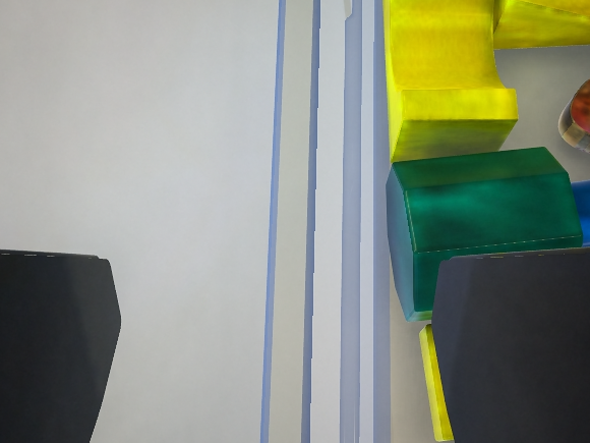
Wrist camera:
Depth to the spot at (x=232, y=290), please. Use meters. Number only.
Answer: 0.220
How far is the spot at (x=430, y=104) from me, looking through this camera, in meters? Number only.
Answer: 0.198
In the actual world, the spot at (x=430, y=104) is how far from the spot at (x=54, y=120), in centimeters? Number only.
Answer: 11.4
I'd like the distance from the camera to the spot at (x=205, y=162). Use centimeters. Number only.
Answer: 23.1
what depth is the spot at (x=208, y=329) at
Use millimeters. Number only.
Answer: 216
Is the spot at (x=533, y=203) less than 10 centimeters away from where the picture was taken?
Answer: No.
